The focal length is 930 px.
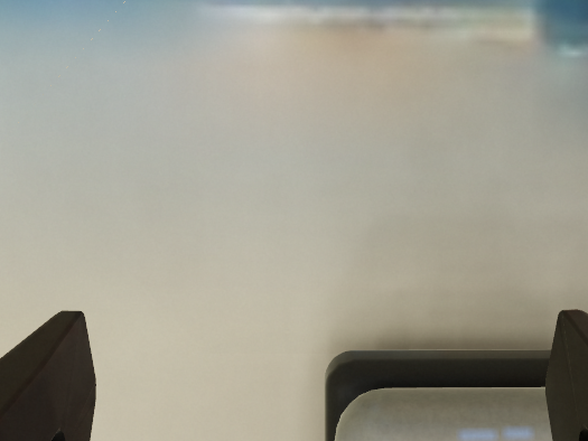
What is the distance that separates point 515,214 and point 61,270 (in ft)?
1.362

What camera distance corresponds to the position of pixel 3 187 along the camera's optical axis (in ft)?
2.765

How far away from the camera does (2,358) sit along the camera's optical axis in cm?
10.1

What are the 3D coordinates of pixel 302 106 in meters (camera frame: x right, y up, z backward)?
(0.008, 0.101, -0.826)

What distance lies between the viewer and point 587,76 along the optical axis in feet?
2.679

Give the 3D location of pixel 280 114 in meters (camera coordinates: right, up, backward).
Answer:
(-0.012, 0.094, -0.827)

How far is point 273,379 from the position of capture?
0.866m

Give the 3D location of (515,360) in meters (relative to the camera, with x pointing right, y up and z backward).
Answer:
(0.183, -0.116, -0.768)

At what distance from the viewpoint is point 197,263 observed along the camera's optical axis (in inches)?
33.47

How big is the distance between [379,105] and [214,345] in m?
0.265

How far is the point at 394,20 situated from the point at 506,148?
0.152m

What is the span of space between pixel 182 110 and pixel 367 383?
0.289m

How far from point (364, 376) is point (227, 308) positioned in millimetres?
159

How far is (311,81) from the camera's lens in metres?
0.822

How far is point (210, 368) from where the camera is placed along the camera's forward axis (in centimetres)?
86.5

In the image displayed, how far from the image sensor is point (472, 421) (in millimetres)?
683

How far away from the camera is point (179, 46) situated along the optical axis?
0.820 metres

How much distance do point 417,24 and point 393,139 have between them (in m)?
0.104
